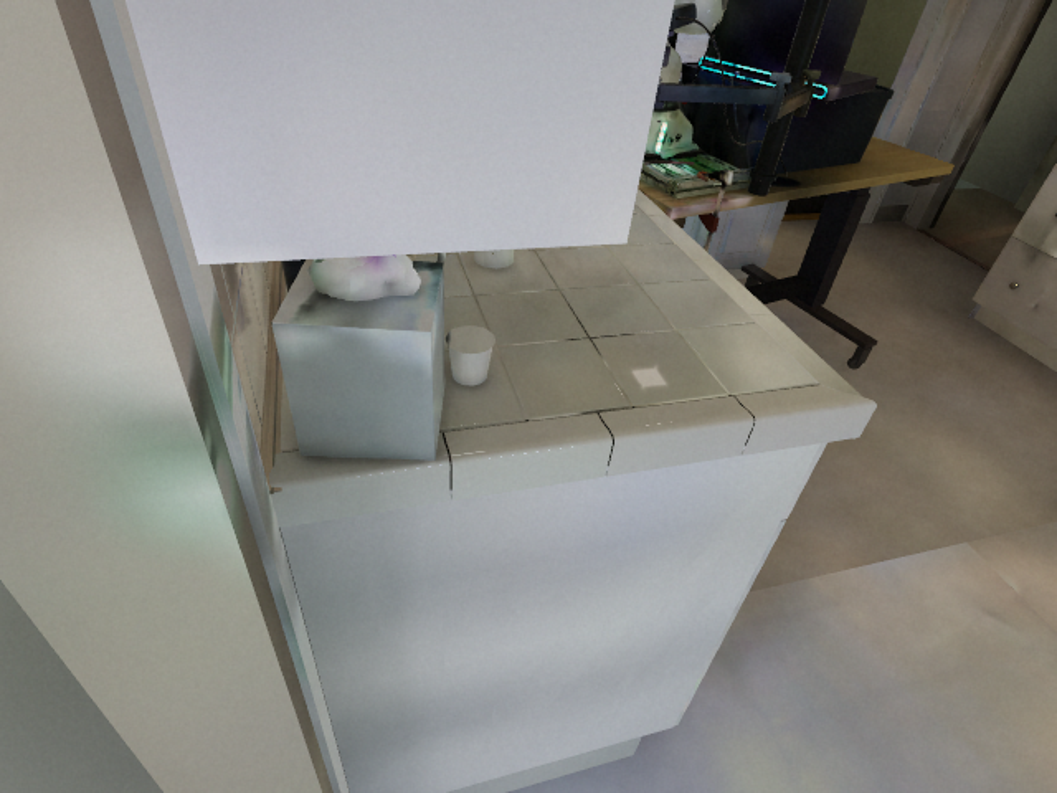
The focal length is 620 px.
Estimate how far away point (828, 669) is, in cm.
140.8
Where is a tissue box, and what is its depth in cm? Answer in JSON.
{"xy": [392, 344], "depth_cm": 46.5}
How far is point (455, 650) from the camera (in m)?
0.779
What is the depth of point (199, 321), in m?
0.345
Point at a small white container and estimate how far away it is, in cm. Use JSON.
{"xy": [463, 362], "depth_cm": 61.1}
